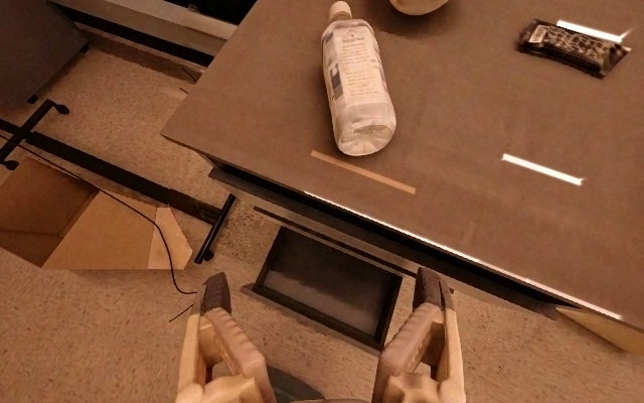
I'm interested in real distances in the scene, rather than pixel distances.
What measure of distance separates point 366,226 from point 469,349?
1051mm

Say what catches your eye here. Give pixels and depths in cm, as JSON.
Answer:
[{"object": "plastic bottle", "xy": [368, 97], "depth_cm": 19.2}, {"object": "black snack bar wrapper", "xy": [566, 40], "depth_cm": 28.3}]

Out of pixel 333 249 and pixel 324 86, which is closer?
pixel 324 86

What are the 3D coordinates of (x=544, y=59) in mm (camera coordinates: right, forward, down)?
(321, 290, -203)

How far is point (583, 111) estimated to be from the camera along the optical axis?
0.265 meters

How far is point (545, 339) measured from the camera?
0.941 m

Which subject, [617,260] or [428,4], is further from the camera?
[428,4]

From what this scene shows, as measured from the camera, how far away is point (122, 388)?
886mm

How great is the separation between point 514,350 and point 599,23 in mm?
1231

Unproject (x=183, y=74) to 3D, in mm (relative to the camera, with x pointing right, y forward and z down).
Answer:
(-946, 1376, -871)

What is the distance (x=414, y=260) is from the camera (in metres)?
0.317

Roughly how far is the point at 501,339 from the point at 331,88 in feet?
4.399

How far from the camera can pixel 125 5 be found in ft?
3.172

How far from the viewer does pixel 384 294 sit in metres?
0.831

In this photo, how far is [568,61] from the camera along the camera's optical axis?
0.935 feet

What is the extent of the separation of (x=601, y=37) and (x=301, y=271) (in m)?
0.926

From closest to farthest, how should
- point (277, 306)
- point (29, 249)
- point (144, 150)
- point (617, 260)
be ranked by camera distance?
point (617, 260) < point (277, 306) < point (29, 249) < point (144, 150)

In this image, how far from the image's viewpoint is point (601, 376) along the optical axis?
2.956ft
